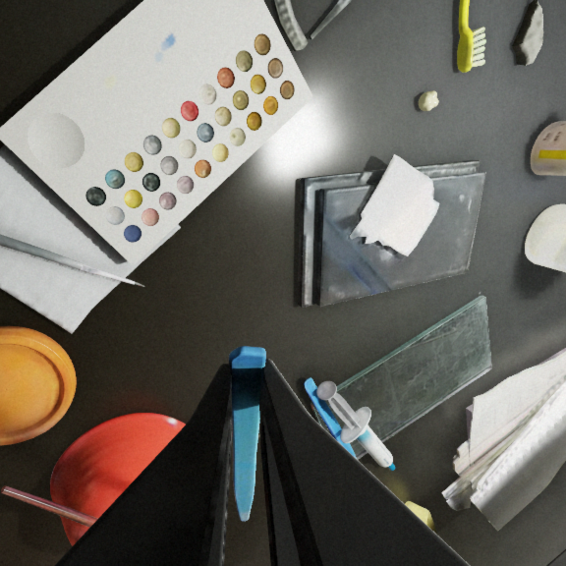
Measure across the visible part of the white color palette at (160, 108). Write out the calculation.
True size: about 15.1 cm
Endpoints: (63, 199), (268, 8)
Apparent size = sqrt((268 - 63)^2 + (199 - 8)^2) = 280 px
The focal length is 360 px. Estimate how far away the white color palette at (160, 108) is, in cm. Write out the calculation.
Depth = focal length * true size / apparent size = 360 * 15.1 / 280 = 19.4 cm
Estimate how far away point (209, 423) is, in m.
0.08
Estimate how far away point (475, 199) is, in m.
0.29
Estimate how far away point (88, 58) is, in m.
0.18
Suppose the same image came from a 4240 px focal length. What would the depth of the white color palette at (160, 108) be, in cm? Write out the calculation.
Depth = focal length * true size / apparent size = 4240 * 15.1 / 280 = 228.7 cm
